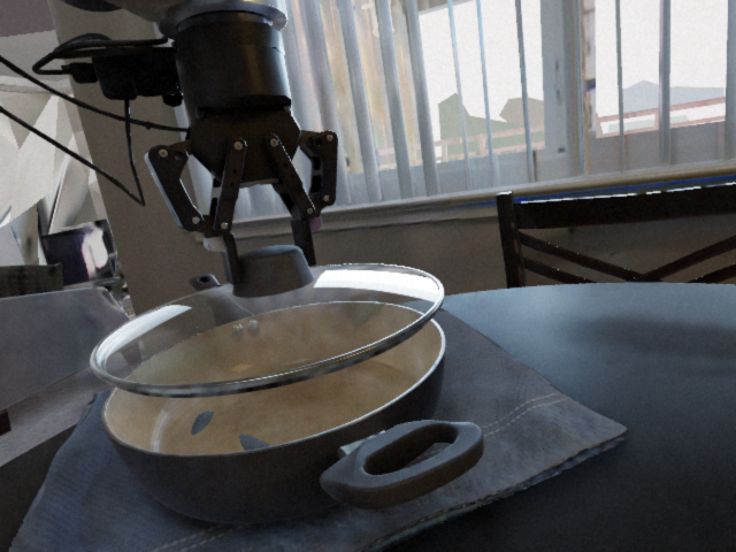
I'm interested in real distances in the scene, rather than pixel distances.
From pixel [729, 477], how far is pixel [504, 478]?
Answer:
13.4 cm.
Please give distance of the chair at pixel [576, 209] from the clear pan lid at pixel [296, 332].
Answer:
67.8 cm.
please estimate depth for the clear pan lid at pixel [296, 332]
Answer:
26.7 cm.
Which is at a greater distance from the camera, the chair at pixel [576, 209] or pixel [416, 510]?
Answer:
The chair at pixel [576, 209].
